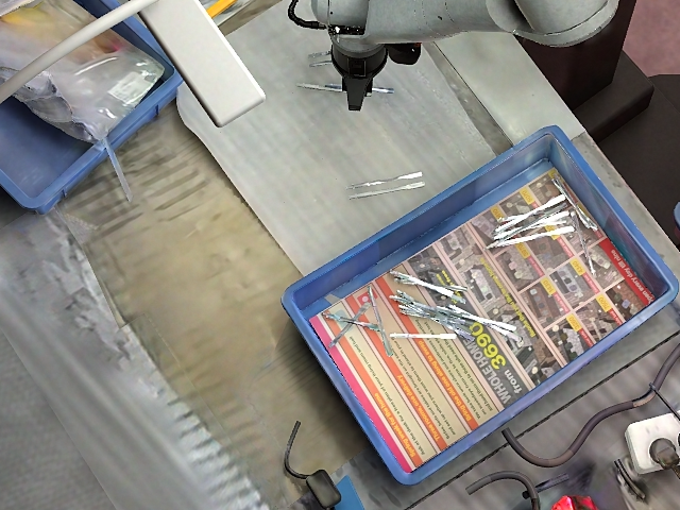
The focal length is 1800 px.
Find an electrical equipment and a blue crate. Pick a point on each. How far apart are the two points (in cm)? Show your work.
Electrical equipment: pixel (646, 452), depth ≈ 225.6 cm
Blue crate: pixel (499, 182), depth ≈ 240.1 cm
Gap across the image ≈ 38.1 cm
Depth gap = 240.1 - 225.6 = 14.5 cm
Distance = √(gap across the image² + depth gap²) = √(38.1² + 14.5²) = 40.8 cm
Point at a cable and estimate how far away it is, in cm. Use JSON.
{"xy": [580, 437], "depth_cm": 225.8}
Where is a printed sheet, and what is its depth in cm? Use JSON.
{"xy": [409, 408], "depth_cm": 230.9}
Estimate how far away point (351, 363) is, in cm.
233.3
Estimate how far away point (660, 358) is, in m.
2.328
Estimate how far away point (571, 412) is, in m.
2.311
